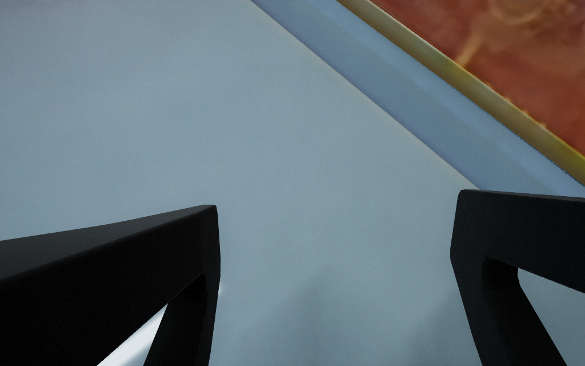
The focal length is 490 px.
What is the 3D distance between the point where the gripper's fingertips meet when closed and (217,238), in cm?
2.2

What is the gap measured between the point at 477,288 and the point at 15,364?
0.069 metres

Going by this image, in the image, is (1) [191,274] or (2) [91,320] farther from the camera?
(1) [191,274]

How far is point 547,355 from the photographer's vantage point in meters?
0.068

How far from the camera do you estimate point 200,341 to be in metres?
0.074

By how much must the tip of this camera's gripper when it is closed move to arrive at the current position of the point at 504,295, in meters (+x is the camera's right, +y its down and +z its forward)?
(0.025, 0.009, -0.016)

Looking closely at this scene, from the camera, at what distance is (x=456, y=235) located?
0.089 metres

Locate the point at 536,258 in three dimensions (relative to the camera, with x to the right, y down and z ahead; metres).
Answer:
(0.031, 0.009, 0.061)

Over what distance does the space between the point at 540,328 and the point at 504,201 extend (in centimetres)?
2.0

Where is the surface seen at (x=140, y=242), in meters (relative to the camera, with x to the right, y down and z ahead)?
(-0.015, 0.006, 0.048)

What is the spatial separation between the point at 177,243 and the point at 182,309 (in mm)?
20

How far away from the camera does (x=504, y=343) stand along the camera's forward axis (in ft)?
0.230

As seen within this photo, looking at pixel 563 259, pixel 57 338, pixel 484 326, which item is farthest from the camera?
pixel 484 326

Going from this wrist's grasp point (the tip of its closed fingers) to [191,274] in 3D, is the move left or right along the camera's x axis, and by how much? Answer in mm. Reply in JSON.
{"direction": "left", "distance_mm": 22}

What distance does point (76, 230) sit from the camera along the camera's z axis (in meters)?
0.050

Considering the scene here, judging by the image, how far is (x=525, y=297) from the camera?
0.075 m

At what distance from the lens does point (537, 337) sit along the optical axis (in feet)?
0.231

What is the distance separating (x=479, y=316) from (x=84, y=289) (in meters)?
0.063

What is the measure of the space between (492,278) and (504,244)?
1.0 centimetres

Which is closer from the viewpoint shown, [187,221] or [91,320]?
[91,320]

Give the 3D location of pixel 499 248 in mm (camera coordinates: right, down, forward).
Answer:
(30, 10, 71)

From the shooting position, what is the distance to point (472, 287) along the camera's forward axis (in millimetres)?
81

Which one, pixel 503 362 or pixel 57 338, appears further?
pixel 503 362

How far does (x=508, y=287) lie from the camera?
0.250 feet

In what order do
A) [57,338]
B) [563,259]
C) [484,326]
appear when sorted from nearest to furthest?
[57,338], [563,259], [484,326]
